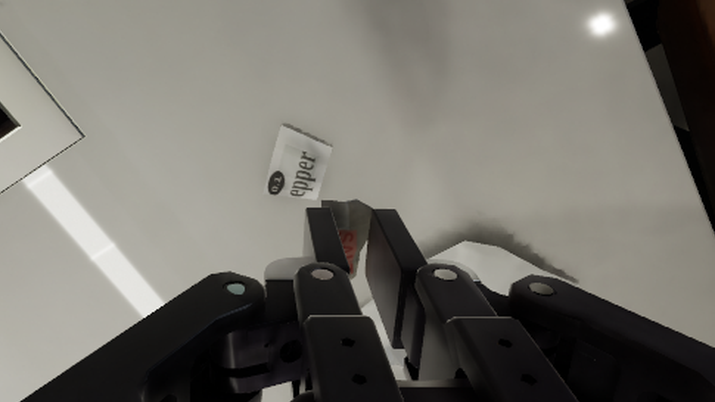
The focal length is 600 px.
Operator: Horizontal and vertical move so the jaws point at the small paper packet located at (294, 161)? Answer in a sentence.
Robot: The lateral and vertical move bringing the gripper in line with the small paper packet located at (294, 161) is 0.010 metres to the left and 0.001 metres up.
Operator: How much distance separates the camera from the small paper packet located at (294, 161)? Answer in a sentence.
Robot: The camera sees the small paper packet located at (294, 161) at a depth of 0.238 metres.
